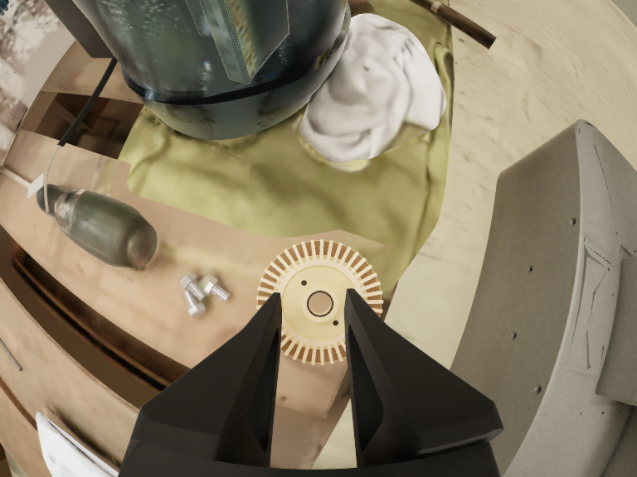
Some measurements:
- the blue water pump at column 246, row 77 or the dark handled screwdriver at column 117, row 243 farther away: dark handled screwdriver
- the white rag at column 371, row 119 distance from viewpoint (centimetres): 12.0
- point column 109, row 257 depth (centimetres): 10.4
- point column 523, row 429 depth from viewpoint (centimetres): 15.8
